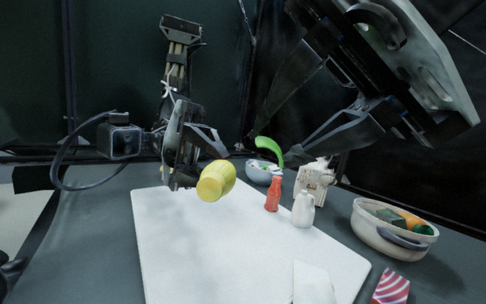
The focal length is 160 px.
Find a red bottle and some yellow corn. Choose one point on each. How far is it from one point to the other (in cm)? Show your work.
Red bottle: at (273, 199), depth: about 32.1 cm
Yellow corn: at (214, 178), depth: about 14.4 cm
Gap in the image plane: about 11.6 cm
Depth gap = 32.1 - 14.4 = 17.7 cm
Straight-line distance = sqrt(gap in the image plane^2 + depth gap^2) = sqrt(11.6^2 + 17.7^2) = 21.2 cm
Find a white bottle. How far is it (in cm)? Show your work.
Location: (304, 199)
Edges: (299, 228), (307, 193)
Size in the image = sqrt((307 - 299)^2 + (228 - 193)^2) = 36 px
Real size: about 6.7 cm
Depth = focal length * real size / size in the image = 160 * 6.7 / 36 = 29.8 cm
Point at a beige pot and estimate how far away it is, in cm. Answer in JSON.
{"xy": [378, 230], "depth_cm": 26.2}
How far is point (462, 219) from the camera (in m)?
0.40
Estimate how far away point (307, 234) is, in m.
0.28
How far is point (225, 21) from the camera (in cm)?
77.0
